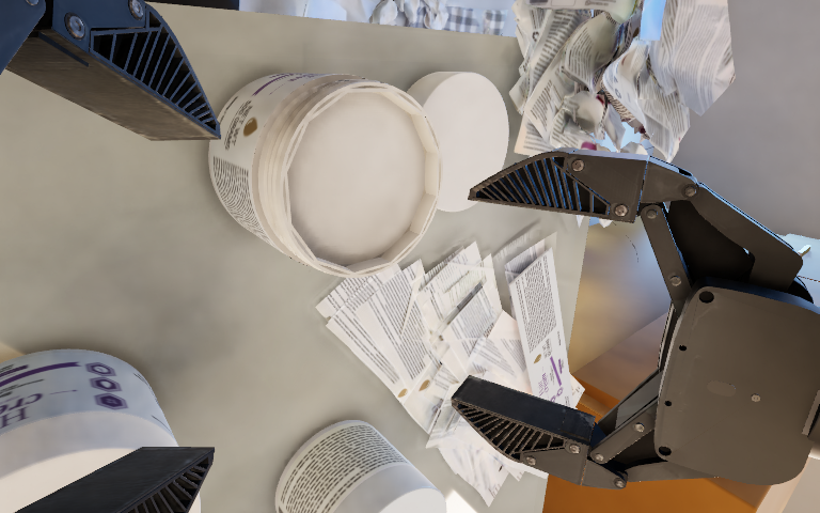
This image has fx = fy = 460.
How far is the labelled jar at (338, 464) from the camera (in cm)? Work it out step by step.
Physical span ≈ 9.3 cm
Edges: (275, 499), (385, 439)
Span in pixels = √((385 - 275)² + (499 - 439)²) = 125 px
Distance from the camera = focal length · physical span / span in pixels = 460 · 9.3 / 125 = 34.2 cm
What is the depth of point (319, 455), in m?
0.348
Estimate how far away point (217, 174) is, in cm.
24.8
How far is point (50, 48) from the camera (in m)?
0.101
